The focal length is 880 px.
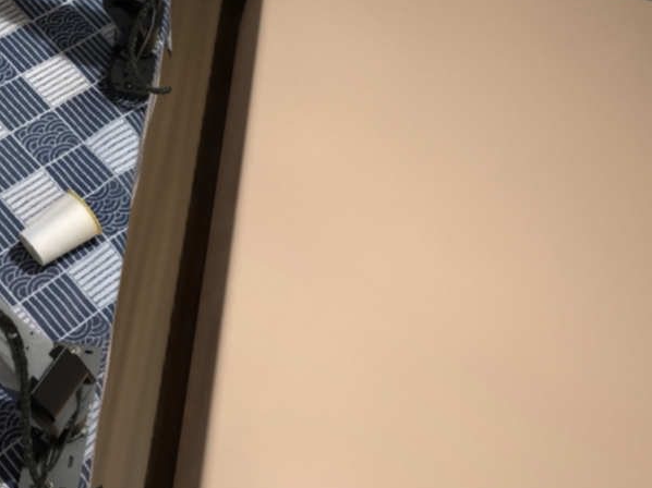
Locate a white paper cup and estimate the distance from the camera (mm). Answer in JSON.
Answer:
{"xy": [56, 239], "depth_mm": 1193}

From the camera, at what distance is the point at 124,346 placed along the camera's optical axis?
1.985 metres

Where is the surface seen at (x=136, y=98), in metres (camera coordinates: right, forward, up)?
(-0.301, 1.394, 0.231)

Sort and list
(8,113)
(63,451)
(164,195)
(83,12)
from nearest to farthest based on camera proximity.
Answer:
(63,451)
(8,113)
(83,12)
(164,195)

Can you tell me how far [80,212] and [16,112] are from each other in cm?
23.7

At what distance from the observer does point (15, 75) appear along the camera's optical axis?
135.6 cm

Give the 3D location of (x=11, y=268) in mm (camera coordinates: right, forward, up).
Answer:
(-434, 1215, -34)

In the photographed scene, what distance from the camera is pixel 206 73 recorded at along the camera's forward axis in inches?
94.25

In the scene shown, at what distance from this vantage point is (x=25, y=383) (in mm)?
958

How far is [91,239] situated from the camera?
4.153ft

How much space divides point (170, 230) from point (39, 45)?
0.811 m

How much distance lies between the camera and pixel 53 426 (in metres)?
1.026

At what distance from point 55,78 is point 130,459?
877mm

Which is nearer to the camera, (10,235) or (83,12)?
(10,235)

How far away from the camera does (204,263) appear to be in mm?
2134

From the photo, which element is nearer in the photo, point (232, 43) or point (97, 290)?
point (97, 290)

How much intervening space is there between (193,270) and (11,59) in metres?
0.847

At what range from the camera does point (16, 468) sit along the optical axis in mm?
1100
